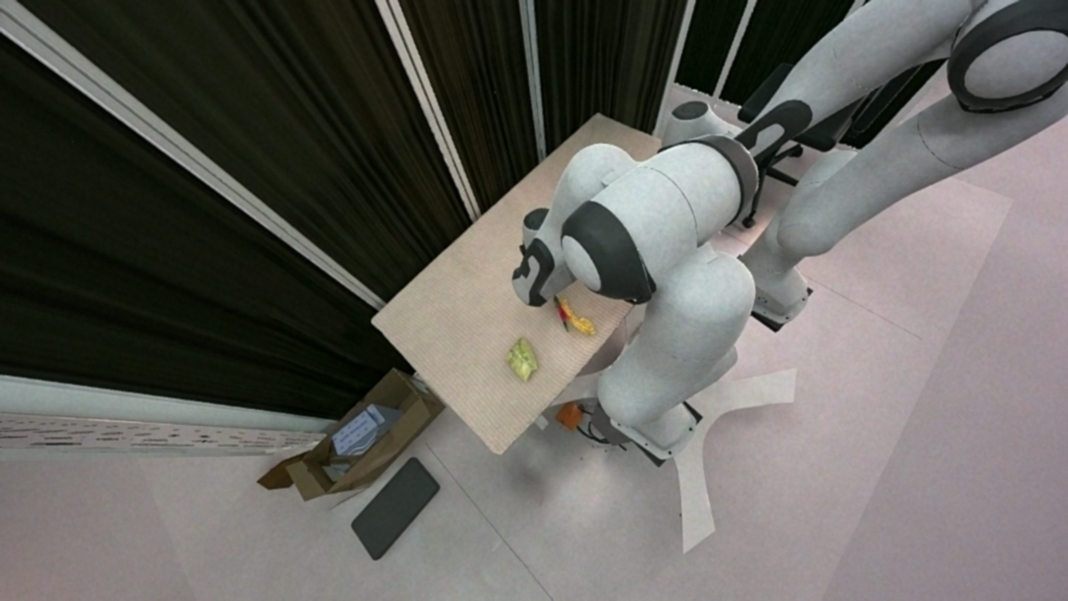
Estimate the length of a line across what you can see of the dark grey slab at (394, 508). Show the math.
True span: about 19.6 cm
Opposite edges: (378, 493), (410, 522)
Apparent span = sqrt((410 - 378)^2 + (522 - 493)^2) = 43 px
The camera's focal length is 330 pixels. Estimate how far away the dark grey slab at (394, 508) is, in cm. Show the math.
Depth = focal length * true span / apparent span = 330 * 19.6 / 43 = 150.4 cm
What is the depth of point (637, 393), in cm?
51.0
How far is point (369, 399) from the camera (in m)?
1.462
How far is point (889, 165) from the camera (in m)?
0.531
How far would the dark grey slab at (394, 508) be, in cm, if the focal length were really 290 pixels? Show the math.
Depth = focal length * true span / apparent span = 290 * 19.6 / 43 = 132.2 cm
